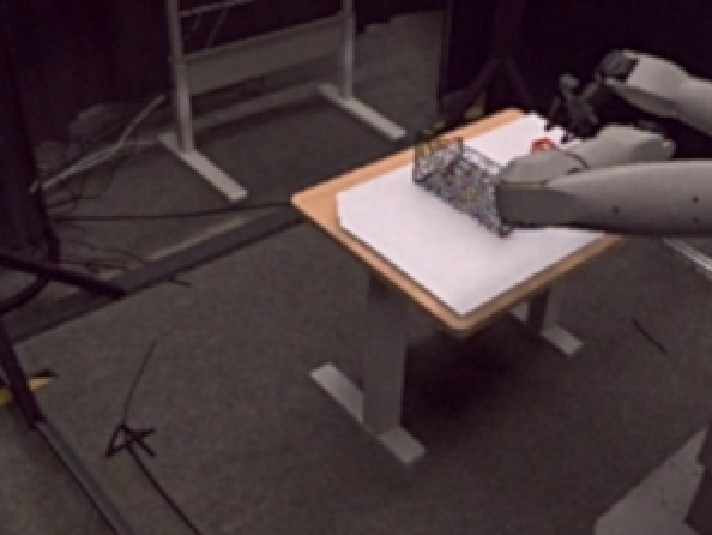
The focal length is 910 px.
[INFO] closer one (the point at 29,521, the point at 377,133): point at 29,521
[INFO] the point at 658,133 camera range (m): 1.7
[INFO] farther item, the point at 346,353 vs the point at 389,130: point at 389,130
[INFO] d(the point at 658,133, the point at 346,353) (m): 1.3
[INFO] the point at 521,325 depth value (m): 2.8
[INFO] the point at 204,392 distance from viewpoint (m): 2.6
